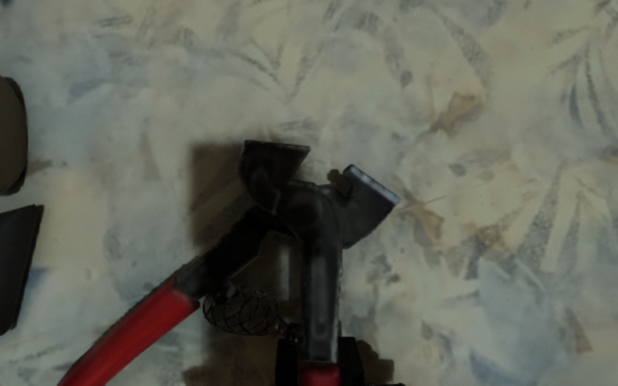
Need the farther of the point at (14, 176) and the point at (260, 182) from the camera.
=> The point at (14, 176).
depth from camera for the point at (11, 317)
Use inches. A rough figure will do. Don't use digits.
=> Seven inches.
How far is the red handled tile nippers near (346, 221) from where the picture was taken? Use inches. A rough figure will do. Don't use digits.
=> Six inches.
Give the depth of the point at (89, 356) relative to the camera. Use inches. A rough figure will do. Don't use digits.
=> Six inches.
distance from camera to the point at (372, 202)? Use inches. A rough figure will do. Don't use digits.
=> Six inches.
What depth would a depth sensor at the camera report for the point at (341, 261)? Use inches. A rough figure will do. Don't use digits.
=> Six inches.
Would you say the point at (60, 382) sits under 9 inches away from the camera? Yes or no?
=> Yes.
